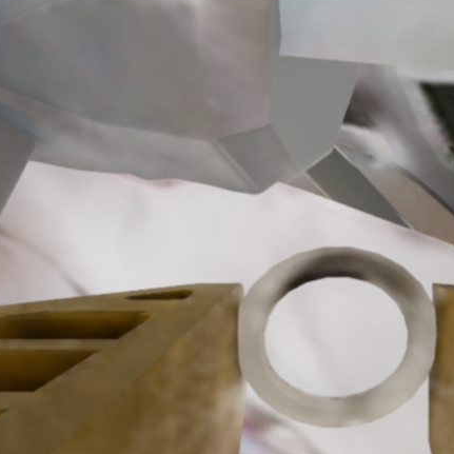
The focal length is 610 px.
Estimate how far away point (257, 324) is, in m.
0.064
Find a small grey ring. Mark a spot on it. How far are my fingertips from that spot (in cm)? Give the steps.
Where the fingertips would meet: pixel (333, 332), depth ≈ 7.1 cm
Small grey ring: pixel (411, 373), depth ≈ 6.6 cm
Forward = object depth - fingertip depth = 6.6 - 7.1 = -0.5 cm
Right of the fingertips ≈ 0.8 cm
Down from the fingertips ≈ 0.3 cm
Distance = √(forward² + right² + down²) = √((-0.5)² + 0.8² + 0.3²) = 1.0 cm
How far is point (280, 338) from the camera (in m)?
0.078
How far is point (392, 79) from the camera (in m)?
0.126
